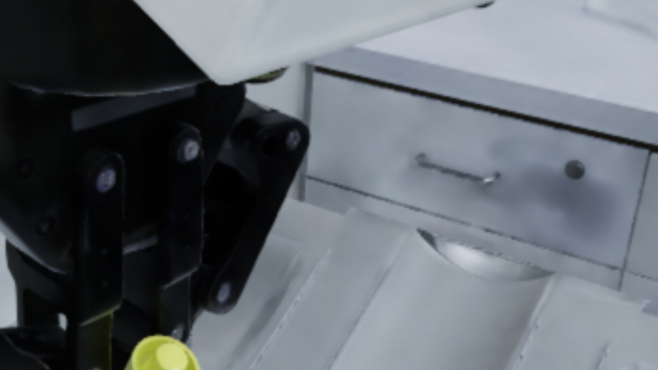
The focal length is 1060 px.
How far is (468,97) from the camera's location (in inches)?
53.89

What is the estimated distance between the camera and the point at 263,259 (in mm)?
659

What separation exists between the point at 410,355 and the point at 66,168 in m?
0.40

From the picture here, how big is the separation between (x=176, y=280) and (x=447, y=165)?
1.16m

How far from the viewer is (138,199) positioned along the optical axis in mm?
258

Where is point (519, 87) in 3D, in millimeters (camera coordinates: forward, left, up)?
(1332, -229, 118)

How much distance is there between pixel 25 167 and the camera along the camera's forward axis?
0.743ft

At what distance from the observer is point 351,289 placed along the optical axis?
2.056ft

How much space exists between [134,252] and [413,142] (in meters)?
1.17

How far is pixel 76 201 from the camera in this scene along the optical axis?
0.24 meters

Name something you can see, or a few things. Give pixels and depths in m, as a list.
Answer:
- flat white packaging (647, 8): 1.590 m
- drawer (487, 184): 1.364 m

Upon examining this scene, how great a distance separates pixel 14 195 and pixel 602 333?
16.84 inches

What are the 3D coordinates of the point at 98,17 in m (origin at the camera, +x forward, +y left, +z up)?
(0.205, 0.045, 0.033)

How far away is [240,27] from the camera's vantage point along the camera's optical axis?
0.439 feet

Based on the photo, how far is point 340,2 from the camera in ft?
0.48
